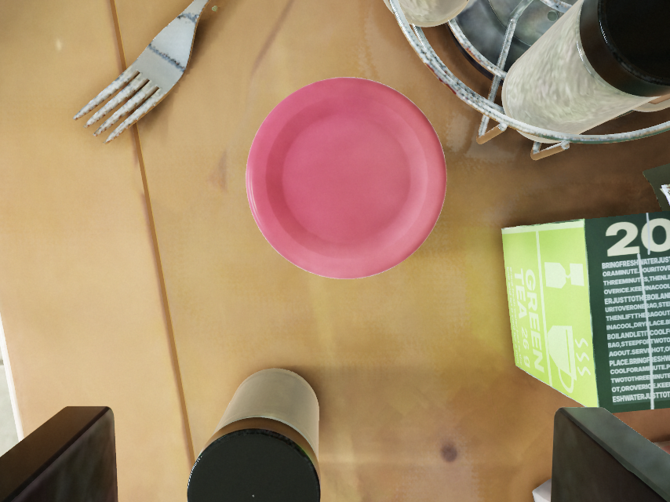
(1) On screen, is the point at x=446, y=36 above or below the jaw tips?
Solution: The point at x=446, y=36 appears above the jaw tips in the shot.
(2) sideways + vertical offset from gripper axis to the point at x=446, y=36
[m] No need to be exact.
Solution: Move the gripper 0.06 metres right and 0.12 metres up.
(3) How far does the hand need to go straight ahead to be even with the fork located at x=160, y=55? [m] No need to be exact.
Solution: About 0.18 metres along the axis.
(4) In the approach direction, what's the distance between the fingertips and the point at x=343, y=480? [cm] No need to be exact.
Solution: About 17 centimetres.
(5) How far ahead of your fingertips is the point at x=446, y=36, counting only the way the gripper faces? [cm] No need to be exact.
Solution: 18 centimetres.
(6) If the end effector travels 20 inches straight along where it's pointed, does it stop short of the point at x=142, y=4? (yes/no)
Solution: No
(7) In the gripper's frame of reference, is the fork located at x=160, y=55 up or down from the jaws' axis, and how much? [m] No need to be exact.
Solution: Move the gripper 0.11 metres up.
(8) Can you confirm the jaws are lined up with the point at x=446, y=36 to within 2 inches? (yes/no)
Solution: No
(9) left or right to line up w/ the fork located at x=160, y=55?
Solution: Should be left.
